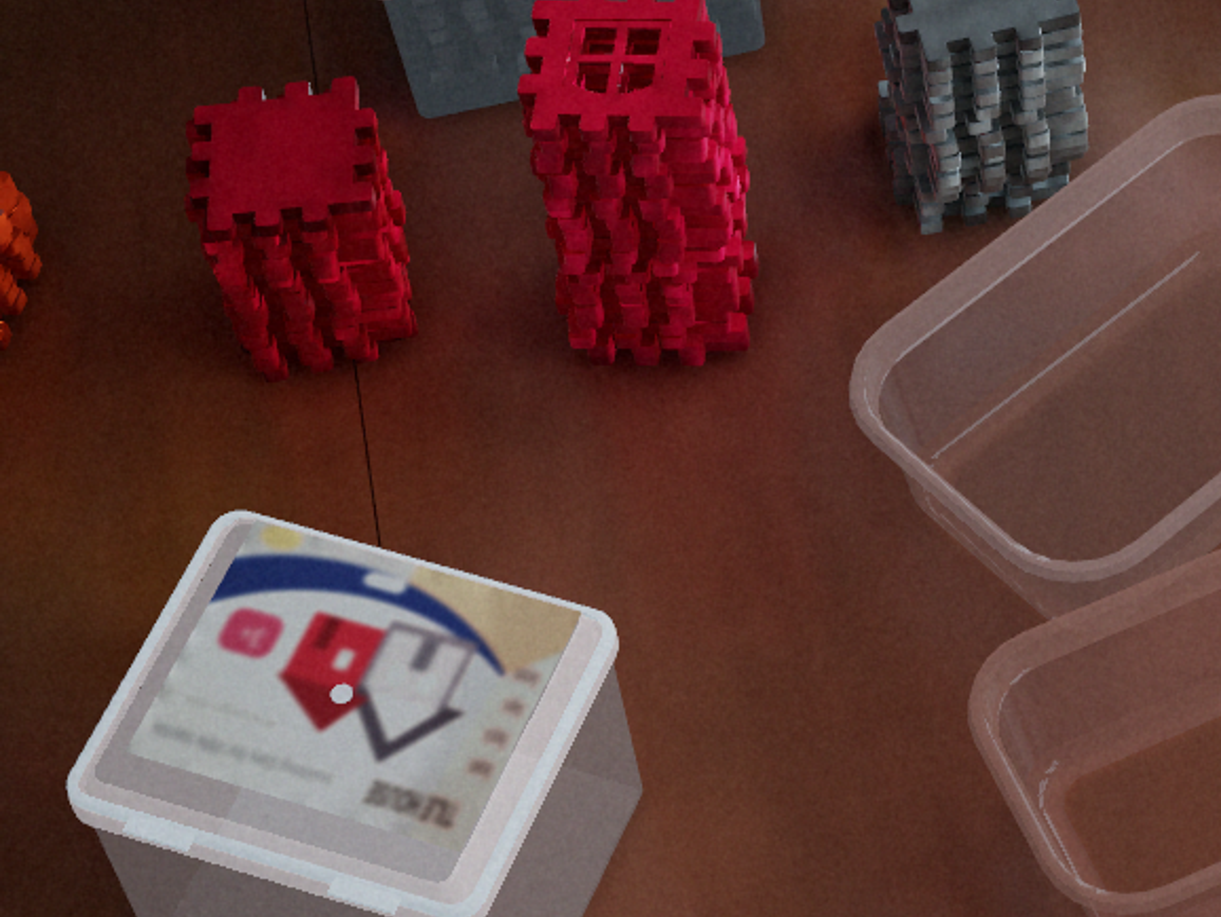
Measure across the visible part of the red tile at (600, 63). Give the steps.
Actual size ≈ 5.4 cm
Endpoints: (526, 62), (709, 66)
Size in the image = √((709 - 526)² + (66 - 62)²) = 183 px
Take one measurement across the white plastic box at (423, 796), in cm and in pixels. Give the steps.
Actual size ≈ 14.7 cm
Endpoints: (112, 699), (612, 855)
Size in the image = √((612 - 112)² + (855 - 699)²) = 524 px
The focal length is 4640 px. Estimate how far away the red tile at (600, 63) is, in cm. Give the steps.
Depth = focal length · actual size / size in the image = 4640 · 5.4 / 183 = 136.9 cm
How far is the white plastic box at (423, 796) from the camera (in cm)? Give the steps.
Depth = focal length · actual size / size in the image = 4640 · 14.7 / 524 = 130.2 cm
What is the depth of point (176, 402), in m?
1.422
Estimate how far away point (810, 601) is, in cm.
136.2
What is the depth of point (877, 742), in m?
1.331
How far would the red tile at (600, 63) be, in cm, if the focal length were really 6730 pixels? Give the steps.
Depth = focal length · actual size / size in the image = 6730 · 5.4 / 183 = 198.6 cm
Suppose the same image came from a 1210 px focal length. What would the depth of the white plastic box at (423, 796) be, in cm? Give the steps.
Depth = focal length · actual size / size in the image = 1210 · 14.7 / 524 = 33.9 cm
